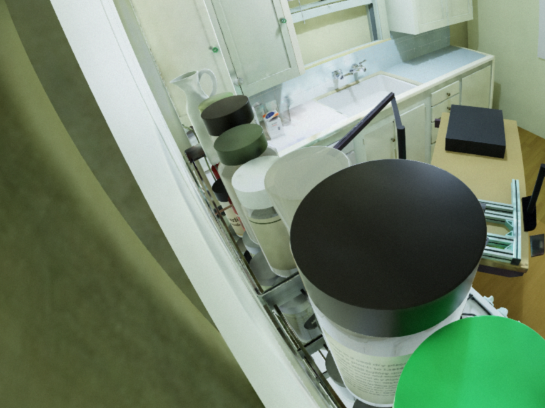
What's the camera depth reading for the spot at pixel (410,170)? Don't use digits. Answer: Four inches
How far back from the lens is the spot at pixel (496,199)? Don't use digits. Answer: Forty-nine inches
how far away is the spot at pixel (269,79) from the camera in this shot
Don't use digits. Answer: Seventy-three inches
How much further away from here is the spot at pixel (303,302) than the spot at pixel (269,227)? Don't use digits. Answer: Two inches
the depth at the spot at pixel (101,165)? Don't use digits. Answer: Nineteen inches
